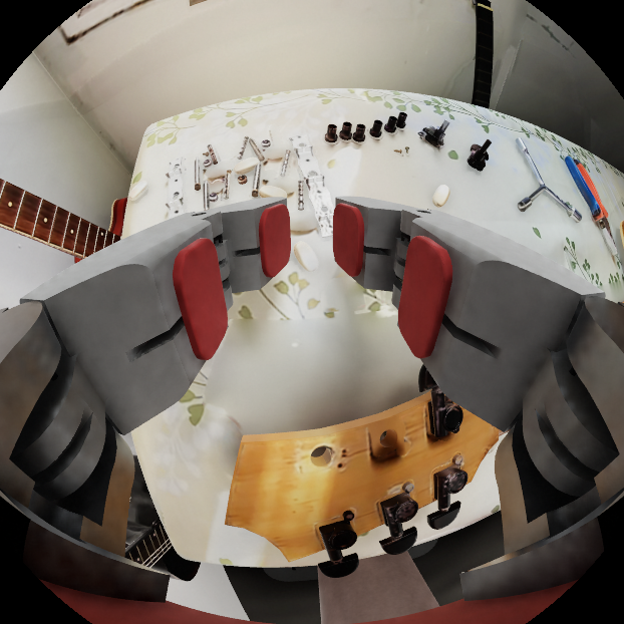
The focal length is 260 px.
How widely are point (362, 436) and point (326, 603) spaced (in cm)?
32.8

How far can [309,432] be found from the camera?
4.77 inches

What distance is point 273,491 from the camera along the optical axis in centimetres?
10.5

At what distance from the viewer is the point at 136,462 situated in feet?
1.15

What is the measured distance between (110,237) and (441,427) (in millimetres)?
440

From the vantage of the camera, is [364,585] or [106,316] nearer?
[106,316]

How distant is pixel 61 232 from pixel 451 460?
0.42 metres

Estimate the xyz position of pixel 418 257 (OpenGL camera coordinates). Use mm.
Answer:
(27, 14, -62)

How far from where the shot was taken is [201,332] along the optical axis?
61 mm

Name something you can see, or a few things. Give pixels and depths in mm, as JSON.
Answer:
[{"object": "wooden guitar", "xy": [394, 475], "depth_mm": 115}, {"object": "white tuner button", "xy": [303, 257], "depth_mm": 161}, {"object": "silver tuner plate", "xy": [304, 153], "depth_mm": 183}]

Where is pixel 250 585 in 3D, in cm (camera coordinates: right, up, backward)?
(-24.4, -110.5, -61.9)

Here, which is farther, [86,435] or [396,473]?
[396,473]

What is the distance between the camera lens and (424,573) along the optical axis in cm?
63.5

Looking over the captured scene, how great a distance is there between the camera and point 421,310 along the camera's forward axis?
62 mm

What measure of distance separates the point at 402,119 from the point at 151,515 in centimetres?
66.7

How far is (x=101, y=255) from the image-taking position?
4.7 cm

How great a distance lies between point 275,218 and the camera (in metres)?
0.11

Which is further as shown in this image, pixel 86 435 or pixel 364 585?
pixel 364 585
